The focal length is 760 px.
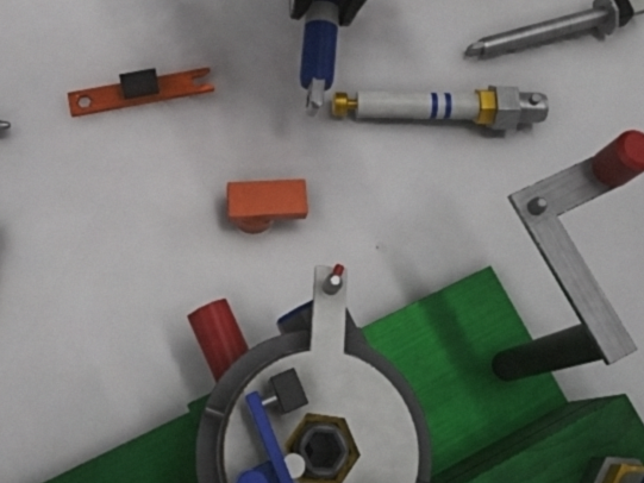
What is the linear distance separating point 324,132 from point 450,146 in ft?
0.220

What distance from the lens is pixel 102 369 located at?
0.348m

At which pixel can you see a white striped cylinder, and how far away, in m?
(502, 106), 0.386 m

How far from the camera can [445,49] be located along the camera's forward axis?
1.366 ft

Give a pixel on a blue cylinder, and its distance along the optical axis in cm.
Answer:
[320,44], 34.5 cm

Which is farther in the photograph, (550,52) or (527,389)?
(550,52)

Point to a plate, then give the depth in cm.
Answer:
(263, 415), 23.4 cm

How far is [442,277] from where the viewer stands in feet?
1.252

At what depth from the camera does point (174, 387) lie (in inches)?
13.79

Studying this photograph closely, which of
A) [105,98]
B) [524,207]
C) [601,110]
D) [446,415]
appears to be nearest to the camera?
[524,207]

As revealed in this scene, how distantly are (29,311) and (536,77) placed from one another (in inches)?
11.39

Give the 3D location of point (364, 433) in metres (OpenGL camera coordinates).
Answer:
(0.013, -0.060, -0.249)

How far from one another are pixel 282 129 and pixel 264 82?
0.028m

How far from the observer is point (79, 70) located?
38.3cm

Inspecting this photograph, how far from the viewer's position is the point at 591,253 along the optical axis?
0.396m

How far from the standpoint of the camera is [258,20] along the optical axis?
0.405m

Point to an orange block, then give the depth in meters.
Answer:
(247, 211), 0.352 meters

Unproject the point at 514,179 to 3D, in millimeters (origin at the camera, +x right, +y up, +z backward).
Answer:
(100, 33, -401)

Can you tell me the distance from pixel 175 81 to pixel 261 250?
0.099m

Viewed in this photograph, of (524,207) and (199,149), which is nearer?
(524,207)

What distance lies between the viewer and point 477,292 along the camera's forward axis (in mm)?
371
